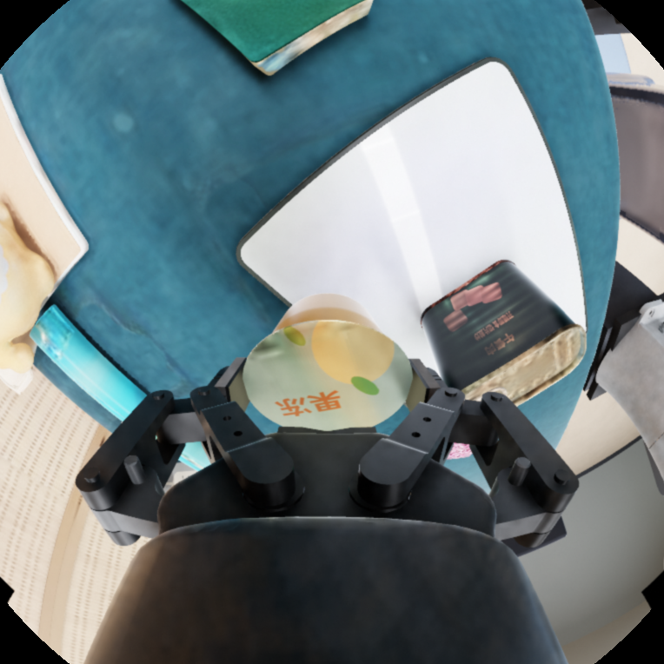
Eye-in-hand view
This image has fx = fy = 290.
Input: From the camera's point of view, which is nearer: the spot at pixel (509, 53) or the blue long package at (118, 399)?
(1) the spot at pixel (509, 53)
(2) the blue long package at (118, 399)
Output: 1
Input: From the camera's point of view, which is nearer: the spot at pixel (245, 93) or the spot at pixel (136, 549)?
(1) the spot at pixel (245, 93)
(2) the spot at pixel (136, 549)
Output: 1
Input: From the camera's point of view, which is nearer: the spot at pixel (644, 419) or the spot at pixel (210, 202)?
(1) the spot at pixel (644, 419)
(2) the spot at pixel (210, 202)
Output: 2
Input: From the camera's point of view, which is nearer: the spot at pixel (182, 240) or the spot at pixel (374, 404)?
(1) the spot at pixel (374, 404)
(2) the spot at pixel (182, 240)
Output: 1
